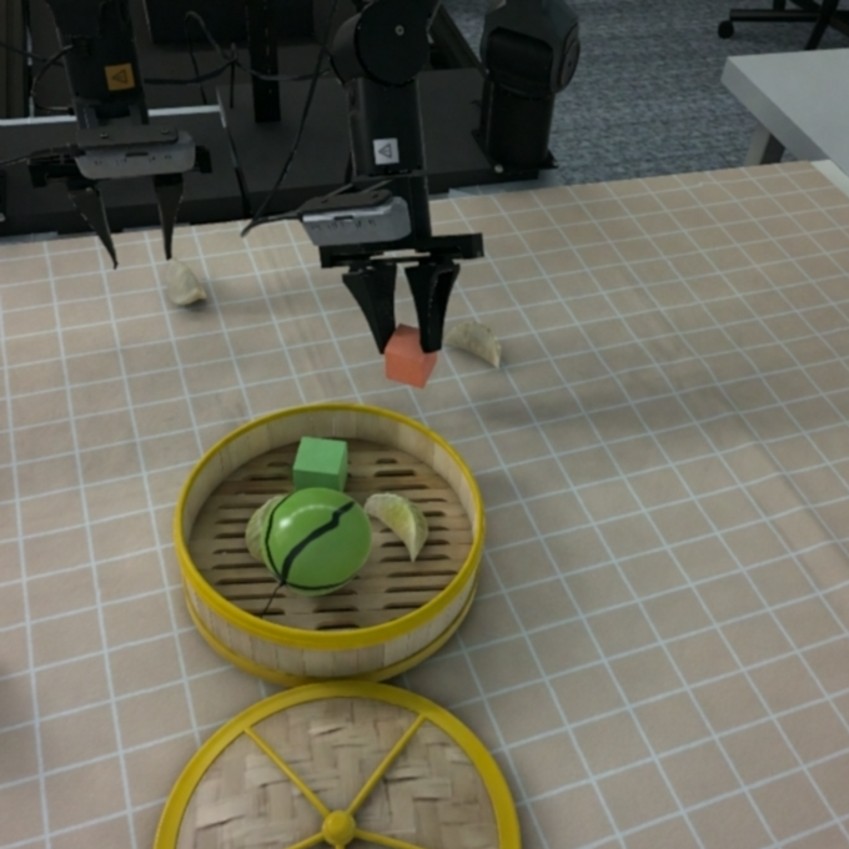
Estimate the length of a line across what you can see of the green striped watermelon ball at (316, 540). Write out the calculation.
Real span ≈ 7.3 cm
Opposite edges: (315, 595), (317, 488)
Span in the image = sqrt((317 - 315)^2 + (595 - 488)^2) = 107 px
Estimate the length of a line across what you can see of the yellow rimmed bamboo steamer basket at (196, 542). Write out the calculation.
Real span ≈ 21.9 cm
Opposite edges: (177, 553), (484, 534)
Span in the image = sqrt((484 - 177)^2 + (553 - 534)^2) = 308 px
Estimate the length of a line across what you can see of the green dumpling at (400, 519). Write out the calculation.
Real span ≈ 5.0 cm
Opposite edges: (377, 494), (423, 543)
Span in the image = sqrt((423 - 377)^2 + (543 - 494)^2) = 67 px
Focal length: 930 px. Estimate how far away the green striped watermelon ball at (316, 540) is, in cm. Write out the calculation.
Depth = focal length * real span / span in the image = 930 * 7.3 / 107 = 63.4 cm
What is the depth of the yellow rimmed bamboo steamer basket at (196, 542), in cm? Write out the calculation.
Depth = focal length * real span / span in the image = 930 * 21.9 / 308 = 66.1 cm
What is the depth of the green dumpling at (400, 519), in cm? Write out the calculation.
Depth = focal length * real span / span in the image = 930 * 5.0 / 67 = 69.4 cm
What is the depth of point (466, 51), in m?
1.323
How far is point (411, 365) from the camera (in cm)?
77.2
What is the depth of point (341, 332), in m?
0.886
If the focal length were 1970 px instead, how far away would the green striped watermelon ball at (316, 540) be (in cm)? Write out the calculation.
Depth = focal length * real span / span in the image = 1970 * 7.3 / 107 = 134.4 cm
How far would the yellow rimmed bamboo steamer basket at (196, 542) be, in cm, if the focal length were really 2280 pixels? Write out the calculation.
Depth = focal length * real span / span in the image = 2280 * 21.9 / 308 = 162.1 cm
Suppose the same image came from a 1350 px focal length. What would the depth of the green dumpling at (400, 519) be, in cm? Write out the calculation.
Depth = focal length * real span / span in the image = 1350 * 5.0 / 67 = 100.7 cm
